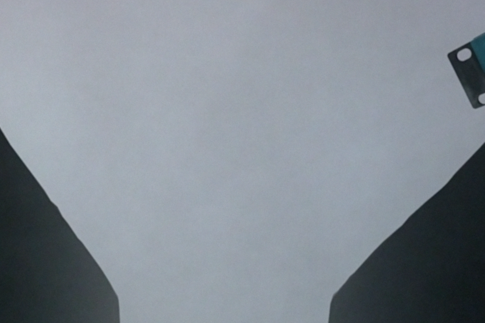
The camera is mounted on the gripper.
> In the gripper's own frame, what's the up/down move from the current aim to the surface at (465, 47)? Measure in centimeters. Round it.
Seen from the wrist camera, the surface at (465, 47) sits off the gripper axis vertically, at 5cm up.
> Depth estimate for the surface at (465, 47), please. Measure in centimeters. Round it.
In this image, the depth of the surface at (465, 47) is roughly 30cm.
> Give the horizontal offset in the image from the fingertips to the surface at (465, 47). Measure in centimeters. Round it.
Lining my fingers up with the surface at (465, 47) takes a sideways move of 16cm to the right.
